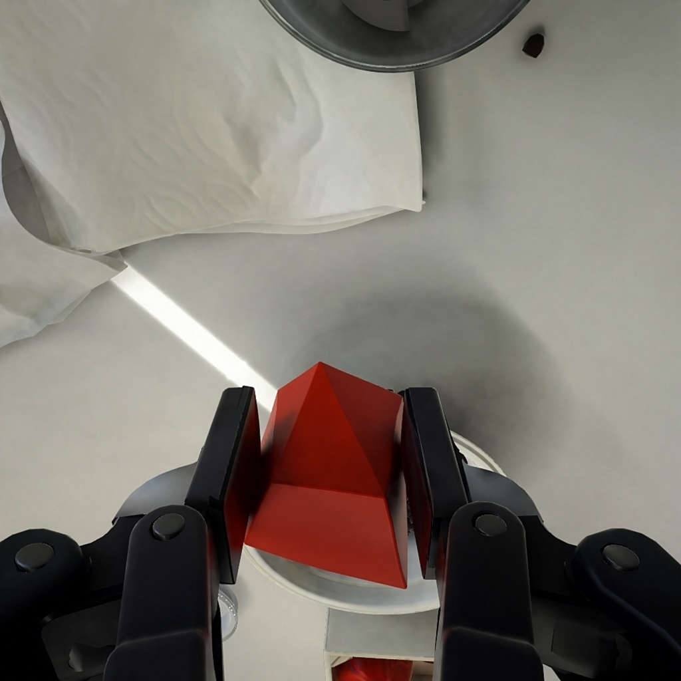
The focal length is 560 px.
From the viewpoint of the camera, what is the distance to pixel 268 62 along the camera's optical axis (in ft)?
0.769

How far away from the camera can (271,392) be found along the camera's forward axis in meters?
0.331

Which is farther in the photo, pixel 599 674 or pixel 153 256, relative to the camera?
pixel 153 256

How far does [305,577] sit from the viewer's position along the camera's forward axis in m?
0.339

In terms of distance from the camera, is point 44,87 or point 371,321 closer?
point 44,87

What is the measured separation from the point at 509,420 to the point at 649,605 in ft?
0.856

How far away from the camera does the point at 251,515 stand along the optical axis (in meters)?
0.121

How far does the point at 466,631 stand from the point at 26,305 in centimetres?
29.0

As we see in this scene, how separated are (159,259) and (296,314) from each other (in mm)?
77

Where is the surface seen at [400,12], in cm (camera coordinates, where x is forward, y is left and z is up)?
(20.8, -2.2, 12.1)

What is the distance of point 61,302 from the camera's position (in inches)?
11.62

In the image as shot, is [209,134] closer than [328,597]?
Yes

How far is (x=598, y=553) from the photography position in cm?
8.4

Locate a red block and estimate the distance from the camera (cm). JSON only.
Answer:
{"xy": [310, 474], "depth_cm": 11.4}

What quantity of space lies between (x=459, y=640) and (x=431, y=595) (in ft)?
0.946

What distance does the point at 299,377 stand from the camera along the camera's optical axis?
0.145 meters

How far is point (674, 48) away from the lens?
0.229 metres

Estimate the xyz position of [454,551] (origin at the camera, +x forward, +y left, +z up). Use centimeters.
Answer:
(8.4, -1.7, -3.2)
